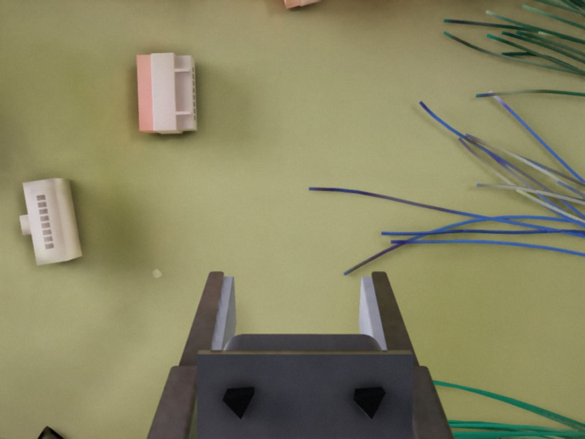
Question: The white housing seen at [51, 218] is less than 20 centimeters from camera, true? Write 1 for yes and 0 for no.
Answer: 0

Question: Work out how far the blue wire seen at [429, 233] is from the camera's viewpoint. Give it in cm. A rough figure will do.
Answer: 26

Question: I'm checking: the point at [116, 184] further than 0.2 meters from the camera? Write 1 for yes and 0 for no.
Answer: 1

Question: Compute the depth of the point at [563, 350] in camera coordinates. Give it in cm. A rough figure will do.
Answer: 27

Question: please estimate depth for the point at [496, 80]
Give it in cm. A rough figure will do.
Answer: 26

